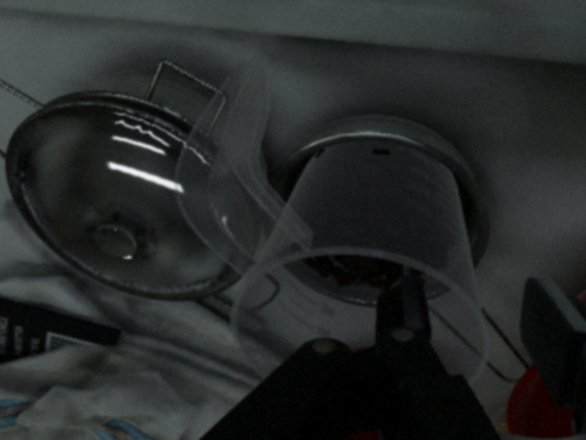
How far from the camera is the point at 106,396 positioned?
0.879 ft

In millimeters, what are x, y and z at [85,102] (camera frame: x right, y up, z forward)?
(-66, 39, 182)

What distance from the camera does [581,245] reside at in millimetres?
223

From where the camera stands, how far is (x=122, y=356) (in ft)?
0.955

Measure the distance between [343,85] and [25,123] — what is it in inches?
4.49

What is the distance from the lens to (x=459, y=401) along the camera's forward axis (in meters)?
0.087

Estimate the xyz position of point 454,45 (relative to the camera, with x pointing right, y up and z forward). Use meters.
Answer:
(0.050, 0.052, 0.152)

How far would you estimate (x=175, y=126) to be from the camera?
7.11 inches

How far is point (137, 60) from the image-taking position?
216 mm

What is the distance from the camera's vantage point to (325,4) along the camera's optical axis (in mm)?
155

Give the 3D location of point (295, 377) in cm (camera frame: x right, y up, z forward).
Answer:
(0.2, -3.3, 10.7)

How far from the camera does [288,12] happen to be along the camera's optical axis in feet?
0.520

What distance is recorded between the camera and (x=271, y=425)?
0.307ft
